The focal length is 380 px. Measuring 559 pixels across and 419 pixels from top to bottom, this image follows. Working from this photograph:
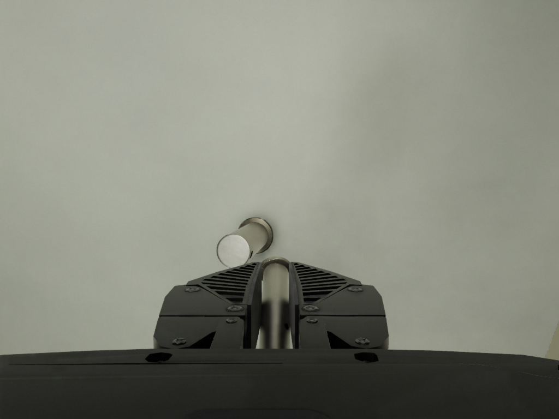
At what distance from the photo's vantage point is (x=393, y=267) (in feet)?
0.87

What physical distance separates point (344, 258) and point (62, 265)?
0.719 ft

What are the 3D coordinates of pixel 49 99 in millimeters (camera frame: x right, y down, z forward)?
(-175, -84, 290)

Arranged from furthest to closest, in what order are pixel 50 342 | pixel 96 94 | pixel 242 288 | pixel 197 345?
pixel 50 342 > pixel 96 94 > pixel 242 288 > pixel 197 345

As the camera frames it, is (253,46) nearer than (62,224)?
Yes

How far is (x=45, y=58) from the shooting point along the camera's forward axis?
0.946ft

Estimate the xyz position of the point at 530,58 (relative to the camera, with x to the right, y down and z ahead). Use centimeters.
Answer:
(16.1, -9.7, 24.4)

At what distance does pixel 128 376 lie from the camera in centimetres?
4.0

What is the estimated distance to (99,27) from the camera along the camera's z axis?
281mm

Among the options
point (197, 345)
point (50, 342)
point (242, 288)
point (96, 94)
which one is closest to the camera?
point (197, 345)

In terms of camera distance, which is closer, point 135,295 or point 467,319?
point 467,319

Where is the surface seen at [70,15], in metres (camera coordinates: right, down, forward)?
(-0.156, -0.145, 0.283)

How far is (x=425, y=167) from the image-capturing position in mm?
258

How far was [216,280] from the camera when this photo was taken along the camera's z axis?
0.480ft

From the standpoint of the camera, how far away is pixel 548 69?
9.58 inches

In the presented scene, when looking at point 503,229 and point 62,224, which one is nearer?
point 503,229

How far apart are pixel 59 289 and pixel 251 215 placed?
0.547 ft

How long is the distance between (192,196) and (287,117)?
9.0cm

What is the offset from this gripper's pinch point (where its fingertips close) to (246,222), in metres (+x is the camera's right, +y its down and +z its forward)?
(-0.022, -0.029, 0.093)

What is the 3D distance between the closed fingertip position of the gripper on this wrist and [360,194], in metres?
0.11

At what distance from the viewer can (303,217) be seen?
0.27 meters

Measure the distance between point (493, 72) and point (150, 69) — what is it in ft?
0.77

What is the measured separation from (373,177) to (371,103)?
5.0cm

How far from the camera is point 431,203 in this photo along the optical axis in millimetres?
259

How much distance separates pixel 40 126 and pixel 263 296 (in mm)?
234

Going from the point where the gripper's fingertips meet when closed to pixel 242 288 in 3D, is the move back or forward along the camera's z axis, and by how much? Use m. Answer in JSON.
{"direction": "back", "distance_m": 0.045}

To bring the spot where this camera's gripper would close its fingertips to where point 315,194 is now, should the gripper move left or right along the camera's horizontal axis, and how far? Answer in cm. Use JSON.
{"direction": "right", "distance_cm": 2.8}
